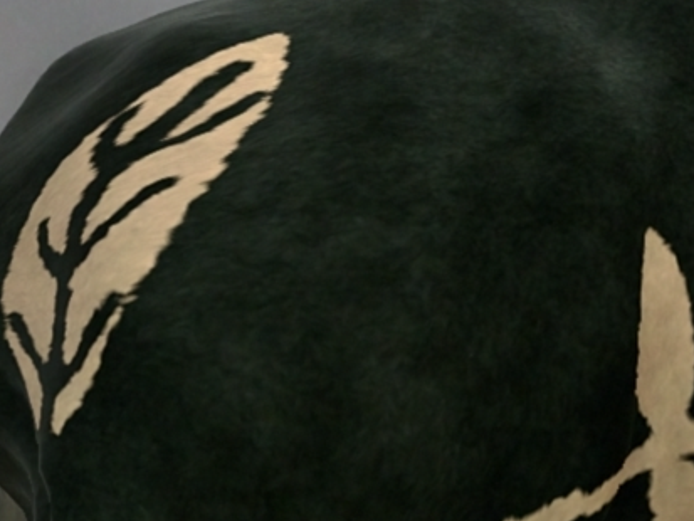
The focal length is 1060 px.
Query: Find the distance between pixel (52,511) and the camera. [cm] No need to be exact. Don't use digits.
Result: Twenty-three centimetres.
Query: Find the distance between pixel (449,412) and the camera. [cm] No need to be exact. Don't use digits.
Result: Twenty-seven centimetres.
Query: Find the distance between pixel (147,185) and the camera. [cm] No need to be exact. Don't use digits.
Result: Twenty-eight centimetres.
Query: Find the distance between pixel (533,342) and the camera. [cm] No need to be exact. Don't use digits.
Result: Twenty-seven centimetres.
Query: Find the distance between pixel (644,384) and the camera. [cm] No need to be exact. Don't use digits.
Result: Twenty-nine centimetres.
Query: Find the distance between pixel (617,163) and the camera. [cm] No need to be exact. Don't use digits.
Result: Twenty-seven centimetres.
